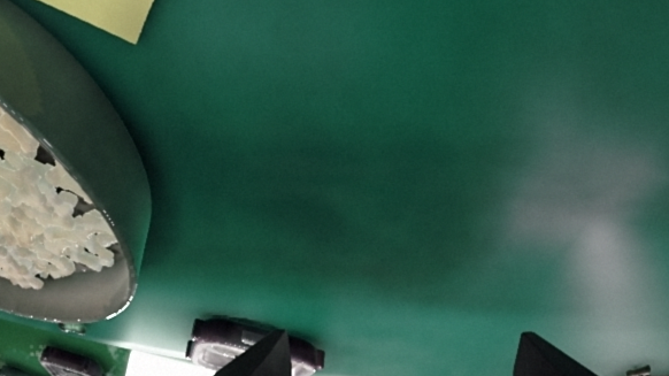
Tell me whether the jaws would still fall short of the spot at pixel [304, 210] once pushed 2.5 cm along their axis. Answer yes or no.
no
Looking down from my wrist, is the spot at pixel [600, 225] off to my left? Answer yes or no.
no
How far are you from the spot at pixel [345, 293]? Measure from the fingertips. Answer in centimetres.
3.5 cm
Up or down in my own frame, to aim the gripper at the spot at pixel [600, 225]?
up
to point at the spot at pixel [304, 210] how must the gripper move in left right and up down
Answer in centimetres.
left by 2.3 cm / up by 3.2 cm
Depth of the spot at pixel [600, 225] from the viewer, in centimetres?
11.2 cm
